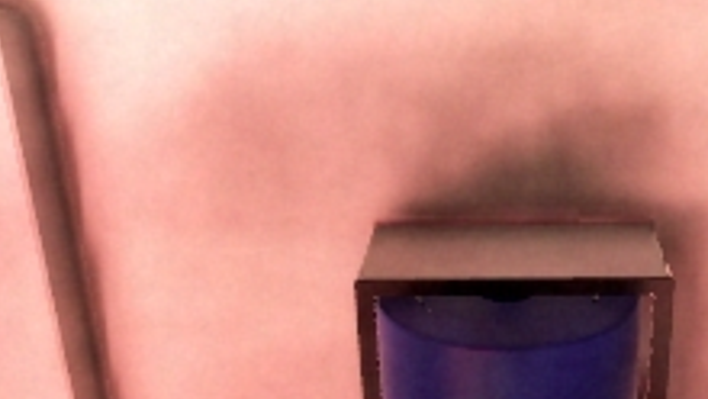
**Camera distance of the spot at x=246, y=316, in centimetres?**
about 14.4 cm

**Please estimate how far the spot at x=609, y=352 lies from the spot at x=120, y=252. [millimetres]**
about 73 mm

